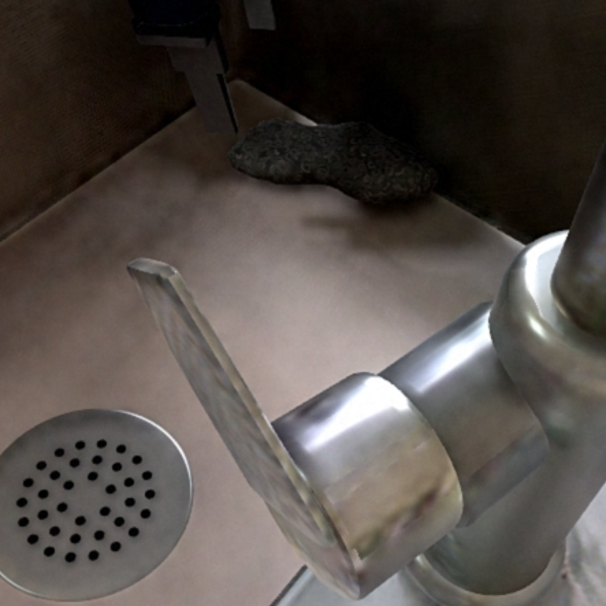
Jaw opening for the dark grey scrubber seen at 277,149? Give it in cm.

4.7

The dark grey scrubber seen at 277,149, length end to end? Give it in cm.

14.0

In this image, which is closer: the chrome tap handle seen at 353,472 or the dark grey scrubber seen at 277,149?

chrome tap handle

